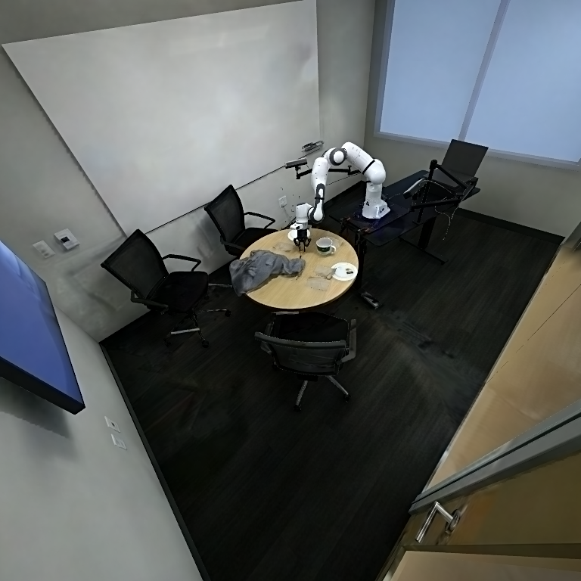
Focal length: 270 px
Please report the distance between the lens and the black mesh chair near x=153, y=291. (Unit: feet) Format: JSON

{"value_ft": 7.7}

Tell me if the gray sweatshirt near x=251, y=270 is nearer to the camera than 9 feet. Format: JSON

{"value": true}

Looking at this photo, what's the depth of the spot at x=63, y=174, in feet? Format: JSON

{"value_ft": 5.9}

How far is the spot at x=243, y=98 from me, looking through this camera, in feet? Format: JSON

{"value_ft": 7.6}

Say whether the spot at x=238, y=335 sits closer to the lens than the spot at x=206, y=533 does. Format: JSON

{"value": false}

